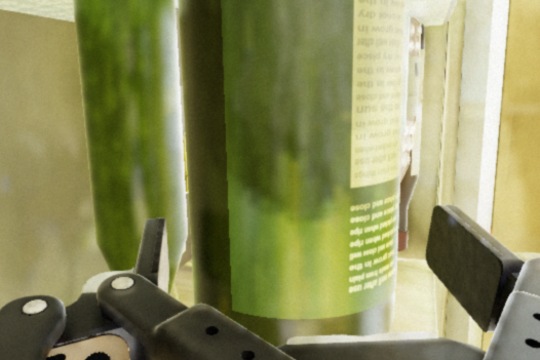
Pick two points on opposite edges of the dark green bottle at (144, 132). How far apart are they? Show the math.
Real span: about 5.7 cm
Opposite edges: (85, 136), (182, 131)
Span in pixels = sqrt((182 - 85)^2 + (136 - 131)^2) = 97 px
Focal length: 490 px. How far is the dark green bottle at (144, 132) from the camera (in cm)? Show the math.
Depth = focal length * real span / span in pixels = 490 * 5.7 / 97 = 28.8 cm
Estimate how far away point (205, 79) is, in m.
0.133
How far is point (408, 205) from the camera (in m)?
0.579
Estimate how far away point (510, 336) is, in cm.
8.5
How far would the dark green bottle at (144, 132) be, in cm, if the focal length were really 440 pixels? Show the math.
Depth = focal length * real span / span in pixels = 440 * 5.7 / 97 = 25.9 cm
